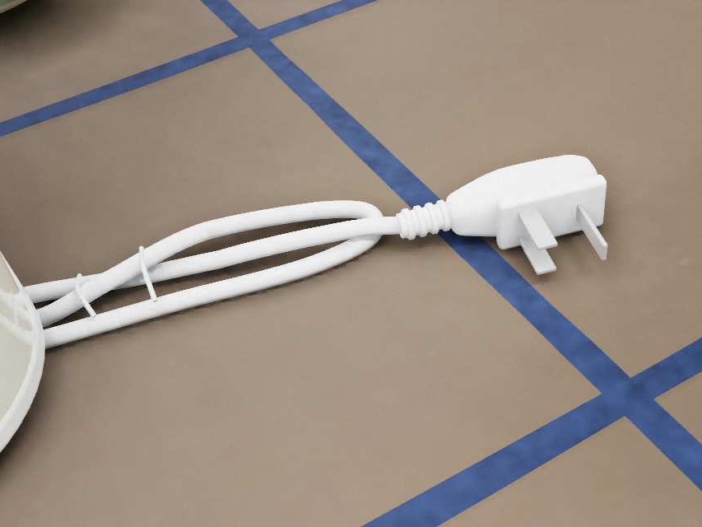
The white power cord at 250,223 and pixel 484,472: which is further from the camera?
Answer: The white power cord at 250,223, it's more distant.
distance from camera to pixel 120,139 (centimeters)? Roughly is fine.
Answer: Pixel 120,139 sits about 38 centimetres away.
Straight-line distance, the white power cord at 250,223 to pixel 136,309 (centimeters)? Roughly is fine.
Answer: Roughly 5 centimetres in a straight line.
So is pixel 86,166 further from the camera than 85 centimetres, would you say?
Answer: No.
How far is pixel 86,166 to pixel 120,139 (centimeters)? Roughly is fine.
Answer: approx 2 centimetres
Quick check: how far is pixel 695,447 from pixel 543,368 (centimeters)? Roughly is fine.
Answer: It comes to 5 centimetres.
